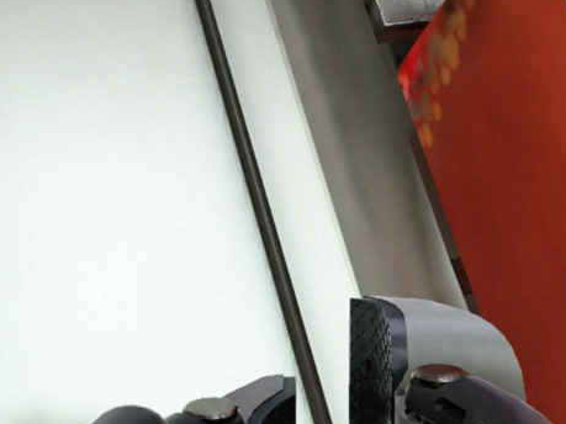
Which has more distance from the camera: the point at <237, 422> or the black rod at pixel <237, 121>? black rod at pixel <237, 121>
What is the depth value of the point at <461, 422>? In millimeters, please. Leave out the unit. 84
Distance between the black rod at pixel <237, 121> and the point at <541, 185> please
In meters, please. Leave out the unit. 0.100
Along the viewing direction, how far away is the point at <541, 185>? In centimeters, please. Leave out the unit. 20.4
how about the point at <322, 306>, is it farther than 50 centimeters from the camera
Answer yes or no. no
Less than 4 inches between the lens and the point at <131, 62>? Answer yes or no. no
